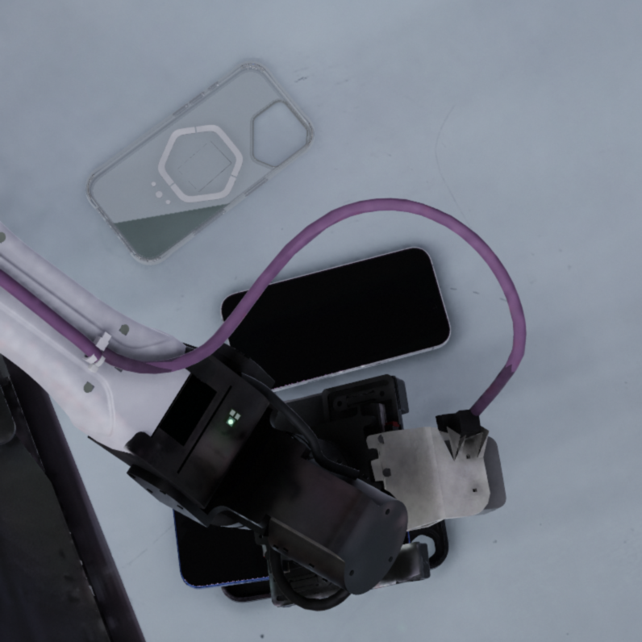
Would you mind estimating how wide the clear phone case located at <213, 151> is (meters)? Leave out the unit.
0.08
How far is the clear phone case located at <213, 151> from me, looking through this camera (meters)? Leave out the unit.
1.57
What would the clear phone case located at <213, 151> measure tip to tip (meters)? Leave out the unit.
0.15
